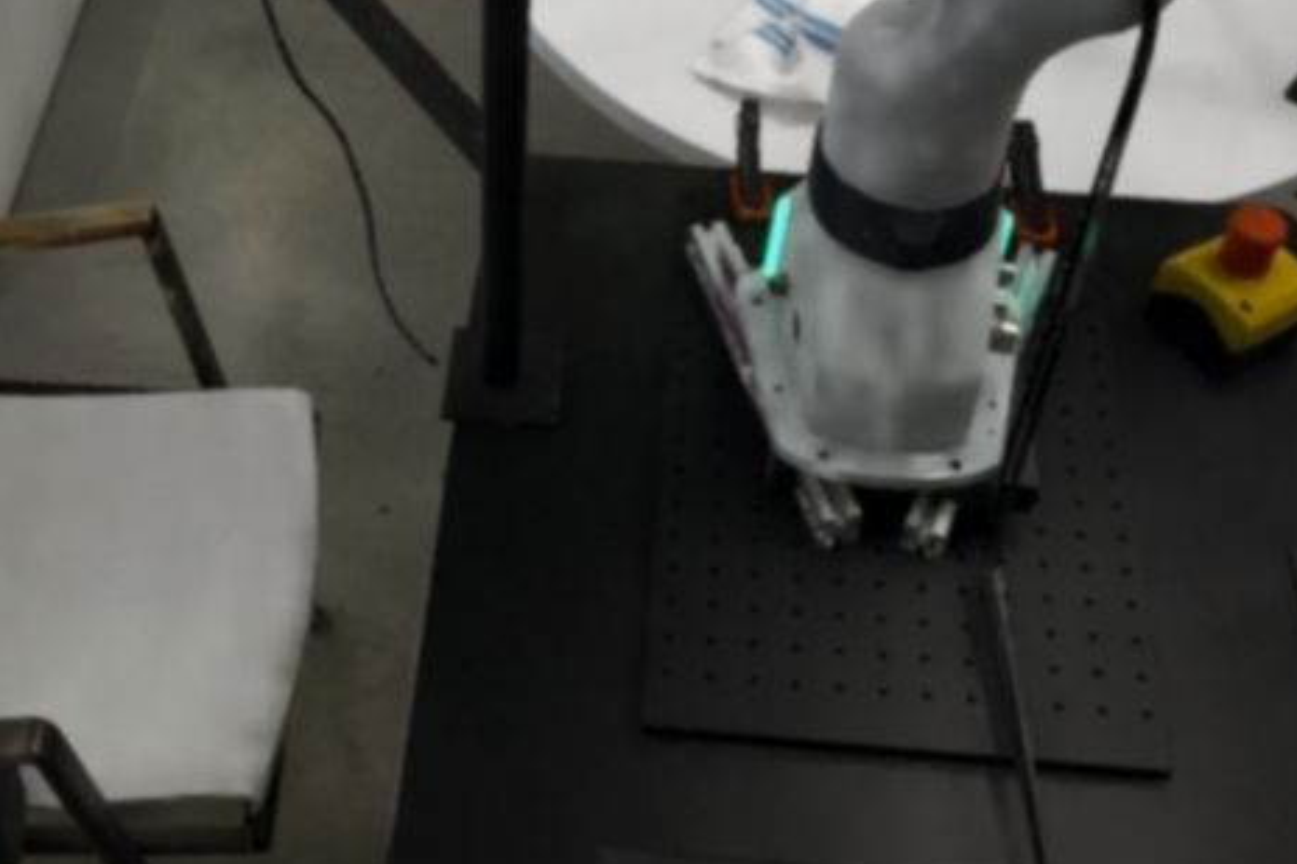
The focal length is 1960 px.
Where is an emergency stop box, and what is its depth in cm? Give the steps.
Position in the image: (1234, 272)
Opposite edges: (1171, 344), (1291, 256)
Size in the image = √((1291 − 1171)² + (344 − 256)²) = 149 px
True size ≈ 9.8 cm
Distance = focal length × true size / size in the image = 1960 × 9.8 / 149 = 128.9 cm
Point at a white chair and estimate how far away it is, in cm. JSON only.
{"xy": [174, 599], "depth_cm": 165.0}
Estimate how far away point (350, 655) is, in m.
2.091
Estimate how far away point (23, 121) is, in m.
2.641
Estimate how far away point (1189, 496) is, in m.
1.261
